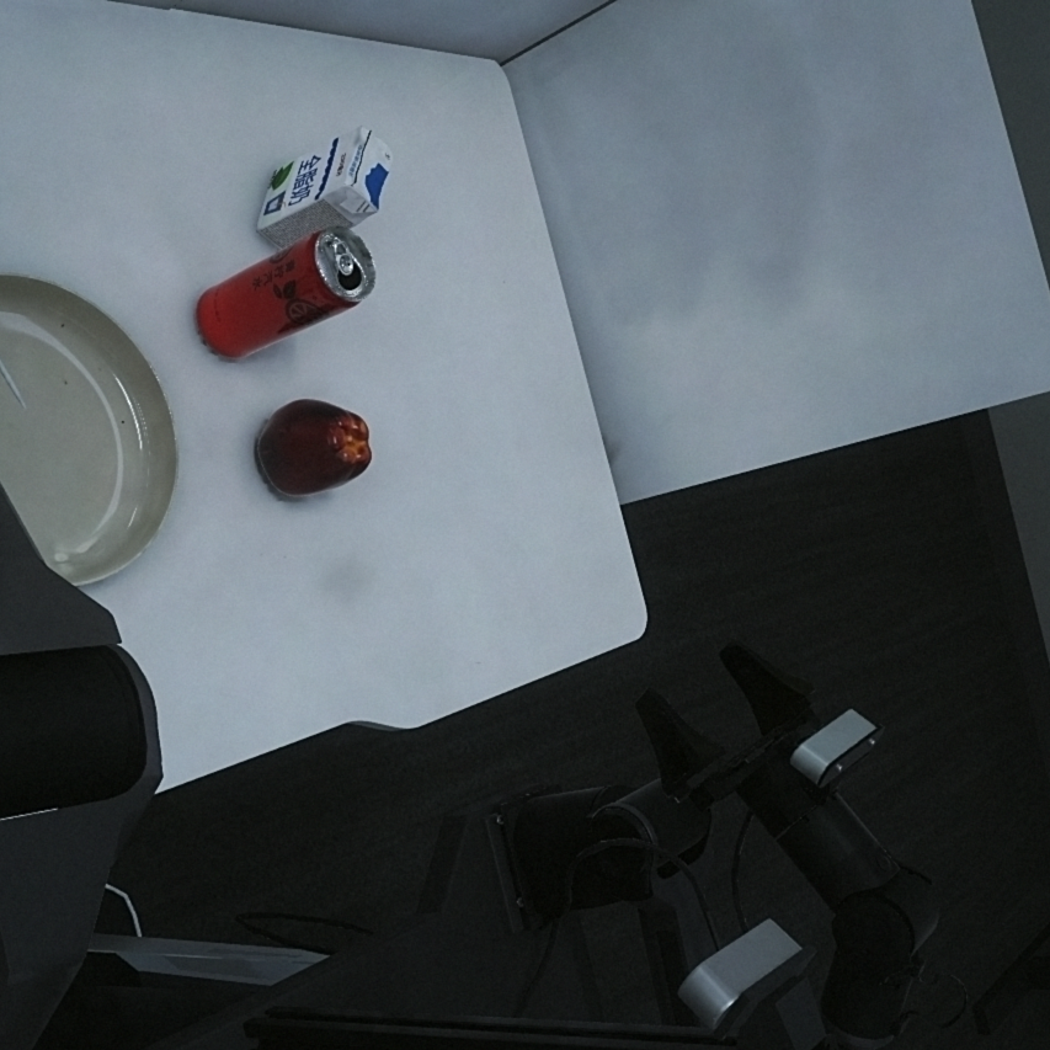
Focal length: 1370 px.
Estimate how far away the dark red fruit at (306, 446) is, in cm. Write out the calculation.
Actual size ≈ 8.6 cm
Edges: (259, 458), (368, 431)
Size in the image = sqrt((368 - 259)^2 + (458 - 431)^2) = 112 px
Distance = focal length * actual size / size in the image = 1370 * 8.6 / 112 = 105.2 cm
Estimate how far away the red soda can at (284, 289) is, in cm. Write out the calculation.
Actual size ≈ 5.6 cm
Edges: (268, 257), (304, 329)
Size in the image = sqrt((304 - 268)^2 + (329 - 257)^2) = 80 px
Distance = focal length * actual size / size in the image = 1370 * 5.6 / 80 = 95.9 cm
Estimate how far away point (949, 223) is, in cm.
115.9
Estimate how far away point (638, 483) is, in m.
1.42
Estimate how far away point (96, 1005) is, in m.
1.32
